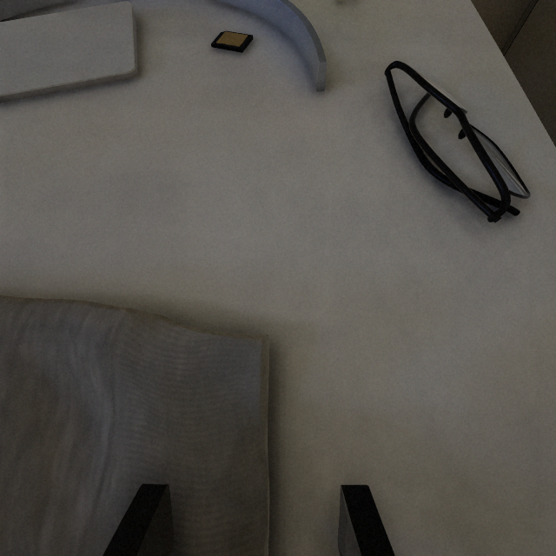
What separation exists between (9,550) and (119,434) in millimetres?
45

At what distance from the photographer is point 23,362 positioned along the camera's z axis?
0.391ft

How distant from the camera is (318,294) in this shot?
0.494 ft

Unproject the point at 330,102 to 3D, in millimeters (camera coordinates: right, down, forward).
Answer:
(42, -139, 216)

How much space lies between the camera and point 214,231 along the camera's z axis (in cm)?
17.1

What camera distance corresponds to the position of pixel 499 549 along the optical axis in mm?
105

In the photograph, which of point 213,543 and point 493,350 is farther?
point 493,350

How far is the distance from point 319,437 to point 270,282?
79 millimetres

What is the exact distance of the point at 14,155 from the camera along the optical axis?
20.8 centimetres

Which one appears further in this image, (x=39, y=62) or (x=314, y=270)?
(x=39, y=62)

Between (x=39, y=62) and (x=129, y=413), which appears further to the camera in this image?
(x=39, y=62)

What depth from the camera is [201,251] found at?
16.5 cm

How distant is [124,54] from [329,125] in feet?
0.651

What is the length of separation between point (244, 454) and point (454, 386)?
101 millimetres

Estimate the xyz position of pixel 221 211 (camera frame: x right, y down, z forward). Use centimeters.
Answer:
(-3.7, -4.3, 17.7)

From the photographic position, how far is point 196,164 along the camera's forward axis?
19.5cm

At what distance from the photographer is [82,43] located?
0.252 meters
